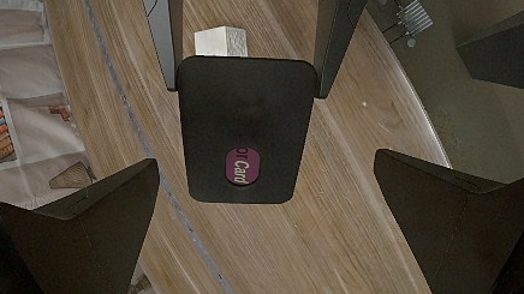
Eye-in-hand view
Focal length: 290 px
Compared with the jaws, the black keycard holder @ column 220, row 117 is off to the left.
Judging by eye, the black keycard holder is 14 cm from the camera.
Relative to the end effector, pixel column 178, row 137 falls on the left.
In the gripper frame, the vertical correction needed to align with the black keycard holder is 1 cm up.
